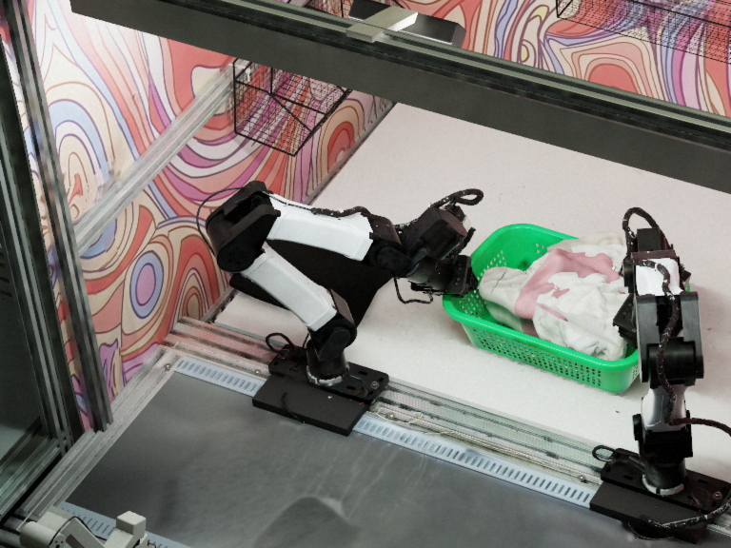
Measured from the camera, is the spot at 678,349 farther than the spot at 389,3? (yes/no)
no

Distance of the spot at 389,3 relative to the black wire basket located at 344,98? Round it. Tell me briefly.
0.5 meters or so.

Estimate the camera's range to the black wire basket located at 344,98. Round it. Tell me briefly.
4.5 meters.

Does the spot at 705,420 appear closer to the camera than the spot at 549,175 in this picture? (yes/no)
yes

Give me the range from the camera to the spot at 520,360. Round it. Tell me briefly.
4.4 meters or so.

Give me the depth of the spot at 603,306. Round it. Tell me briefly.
Its depth is about 4.4 meters.

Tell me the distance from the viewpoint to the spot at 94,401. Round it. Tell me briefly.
I'd say 4.4 meters.

